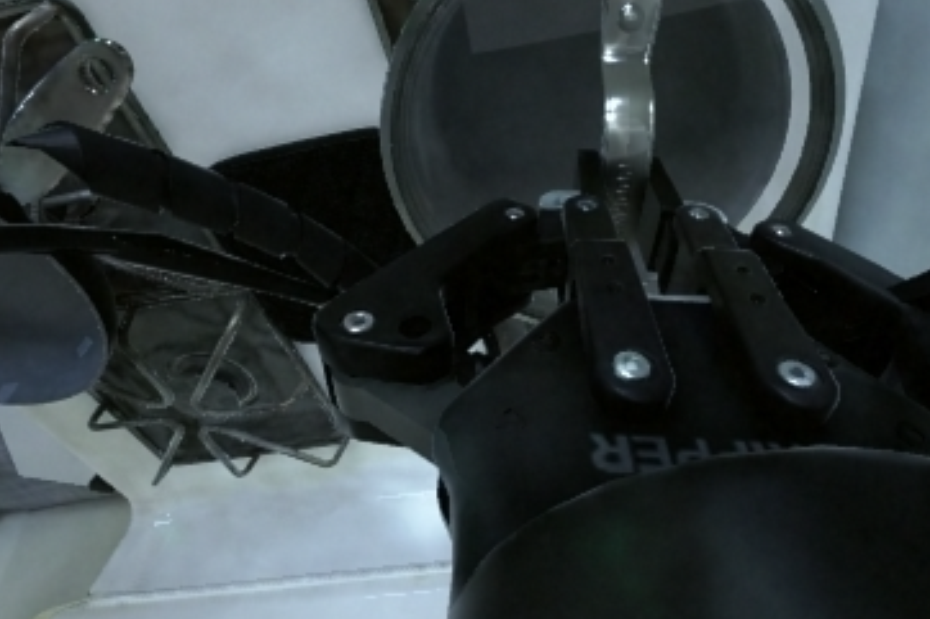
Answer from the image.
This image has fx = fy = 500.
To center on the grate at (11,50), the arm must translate left.
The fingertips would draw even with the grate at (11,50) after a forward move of 5.3 in.
